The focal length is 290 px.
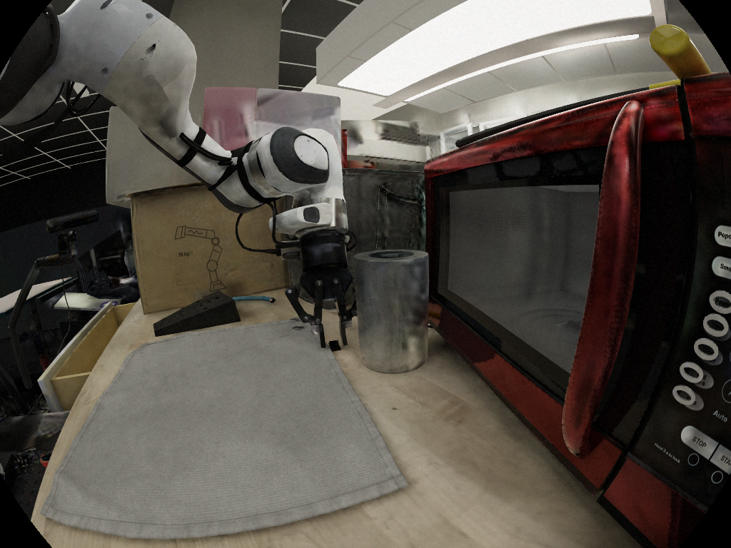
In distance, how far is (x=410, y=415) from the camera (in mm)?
279

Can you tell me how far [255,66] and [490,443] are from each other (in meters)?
1.808

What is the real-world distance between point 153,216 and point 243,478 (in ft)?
2.252

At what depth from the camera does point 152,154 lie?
26.08 inches

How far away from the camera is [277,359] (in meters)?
0.407

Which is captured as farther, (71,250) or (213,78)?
(213,78)

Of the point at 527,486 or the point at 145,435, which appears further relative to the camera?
the point at 145,435

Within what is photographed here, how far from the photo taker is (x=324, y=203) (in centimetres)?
41.1

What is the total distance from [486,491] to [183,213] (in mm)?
815

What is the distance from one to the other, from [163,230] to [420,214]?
0.666 meters

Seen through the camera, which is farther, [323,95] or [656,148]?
[323,95]

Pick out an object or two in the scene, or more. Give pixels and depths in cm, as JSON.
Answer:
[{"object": "silver cylinder", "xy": [383, 330], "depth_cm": 35.4}, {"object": "grey cloth", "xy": [251, 464], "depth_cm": 20.5}, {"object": "black wedge block", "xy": [218, 314], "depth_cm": 55.7}]

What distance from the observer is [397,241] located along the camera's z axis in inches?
26.23

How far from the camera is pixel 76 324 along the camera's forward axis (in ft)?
2.696

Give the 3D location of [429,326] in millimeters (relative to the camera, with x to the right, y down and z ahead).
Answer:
(115, 95, 503)

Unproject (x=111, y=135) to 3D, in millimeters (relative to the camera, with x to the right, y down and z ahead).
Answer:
(-731, -400, 525)

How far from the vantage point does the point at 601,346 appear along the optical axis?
0.103 metres

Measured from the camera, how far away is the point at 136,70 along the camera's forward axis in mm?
160
